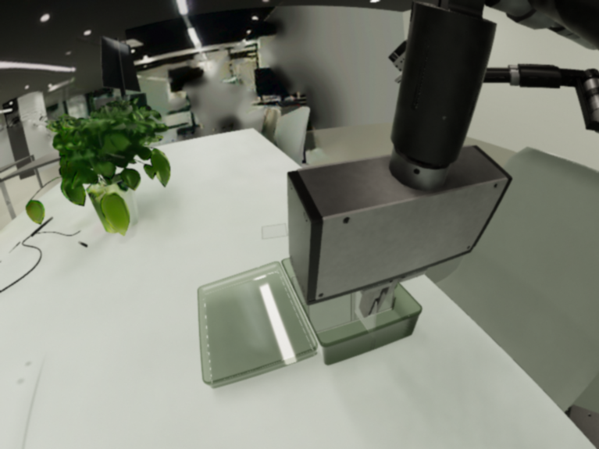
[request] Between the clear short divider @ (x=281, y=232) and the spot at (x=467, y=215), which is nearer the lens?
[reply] The spot at (x=467, y=215), I think.
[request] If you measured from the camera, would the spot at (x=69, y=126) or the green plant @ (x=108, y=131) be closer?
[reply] The spot at (x=69, y=126) is closer.
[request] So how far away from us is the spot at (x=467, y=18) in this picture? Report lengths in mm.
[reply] About 93 millimetres from the camera.
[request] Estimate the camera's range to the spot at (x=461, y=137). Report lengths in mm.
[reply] About 138 millimetres from the camera.
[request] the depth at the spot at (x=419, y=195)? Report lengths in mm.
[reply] Maybe 161 millimetres.
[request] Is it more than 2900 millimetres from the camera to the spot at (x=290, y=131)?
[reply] No
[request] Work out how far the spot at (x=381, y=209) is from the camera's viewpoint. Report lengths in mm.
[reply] The camera is 156 millimetres from the spot at (x=381, y=209).
